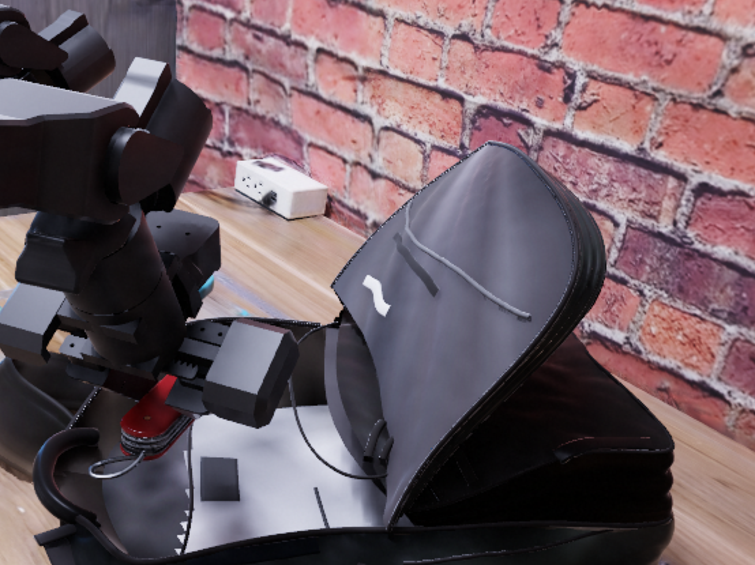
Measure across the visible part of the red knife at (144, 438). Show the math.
Real size ≈ 3.6 cm
Endpoints: (122, 416), (162, 456)
Size in the image = √((162 − 122)² + (456 − 416)²) = 57 px
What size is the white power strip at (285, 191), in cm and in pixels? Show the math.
Real size ≈ 15.8 cm
Endpoints: (235, 166), (324, 212)
Size in the image = √((324 − 235)² + (212 − 166)²) = 100 px
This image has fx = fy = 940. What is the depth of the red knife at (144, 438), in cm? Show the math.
Distance from the camera = focal length × real size / size in the image = 940 × 3.6 / 57 = 59.4 cm
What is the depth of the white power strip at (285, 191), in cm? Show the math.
Distance from the camera = focal length × real size / size in the image = 940 × 15.8 / 100 = 148.5 cm
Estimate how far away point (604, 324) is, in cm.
110.6
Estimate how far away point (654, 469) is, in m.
0.63
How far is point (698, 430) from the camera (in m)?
1.02
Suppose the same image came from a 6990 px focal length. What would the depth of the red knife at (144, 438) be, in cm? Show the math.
Distance from the camera = focal length × real size / size in the image = 6990 × 3.6 / 57 = 441.5 cm
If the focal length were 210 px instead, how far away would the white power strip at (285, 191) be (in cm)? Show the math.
Distance from the camera = focal length × real size / size in the image = 210 × 15.8 / 100 = 33.2 cm
